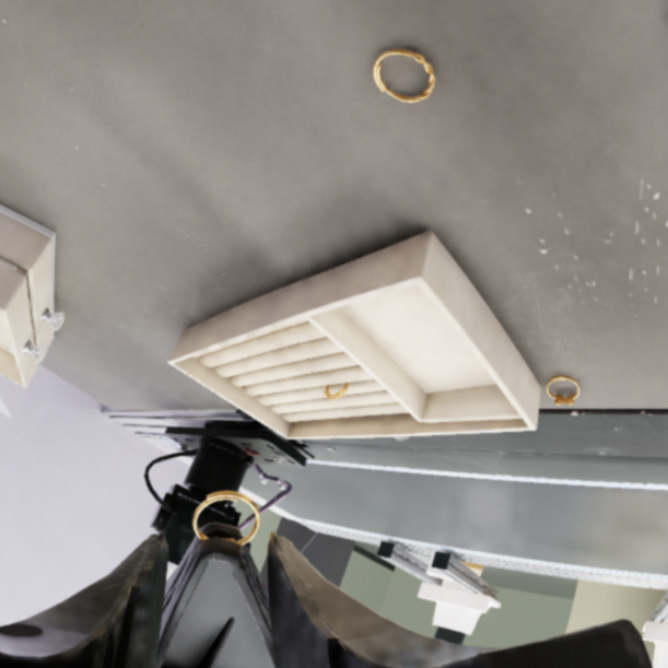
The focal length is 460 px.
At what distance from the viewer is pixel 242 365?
336 millimetres

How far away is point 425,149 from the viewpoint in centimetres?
16.6

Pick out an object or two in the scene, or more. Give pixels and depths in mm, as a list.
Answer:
- beige jewelry tray [353,323]: 266 mm

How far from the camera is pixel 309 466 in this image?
1.840 feet

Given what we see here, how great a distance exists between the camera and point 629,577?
575mm

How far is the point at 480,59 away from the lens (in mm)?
129

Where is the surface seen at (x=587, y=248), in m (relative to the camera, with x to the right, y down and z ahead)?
(0.107, -0.039, 0.175)

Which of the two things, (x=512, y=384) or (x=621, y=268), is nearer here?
(x=621, y=268)

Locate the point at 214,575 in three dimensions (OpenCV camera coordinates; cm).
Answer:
(-3.6, 7.6, 12.9)

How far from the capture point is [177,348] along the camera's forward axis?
1.095ft

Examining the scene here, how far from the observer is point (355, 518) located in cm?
76.0

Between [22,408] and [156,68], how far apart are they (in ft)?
2.074

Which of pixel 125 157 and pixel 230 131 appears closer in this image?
pixel 230 131

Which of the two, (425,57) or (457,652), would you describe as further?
(425,57)

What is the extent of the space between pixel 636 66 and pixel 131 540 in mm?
874

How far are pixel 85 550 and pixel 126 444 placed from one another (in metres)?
0.202

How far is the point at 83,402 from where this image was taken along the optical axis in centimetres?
67.7

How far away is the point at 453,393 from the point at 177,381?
284 mm
